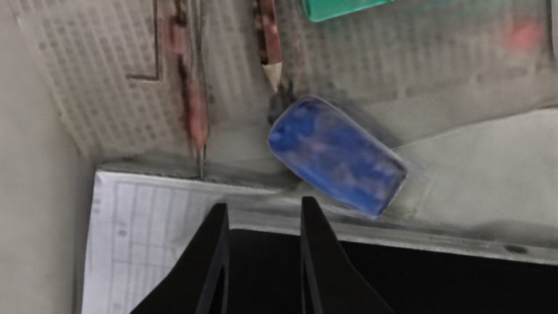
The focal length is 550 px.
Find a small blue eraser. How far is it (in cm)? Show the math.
Pixel: (343, 147)
Edges: (282, 114), (392, 200)
Size in pixels = √((392 - 282)² + (200 - 114)²) = 140 px
Actual size ≈ 4.9 cm
Distance = focal length × actual size / size in pixels = 550 × 4.9 / 140 = 19.2 cm
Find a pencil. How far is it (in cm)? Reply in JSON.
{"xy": [267, 31], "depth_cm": 17.4}
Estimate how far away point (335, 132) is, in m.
0.18
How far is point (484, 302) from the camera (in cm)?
21.4
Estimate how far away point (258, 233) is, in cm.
19.6
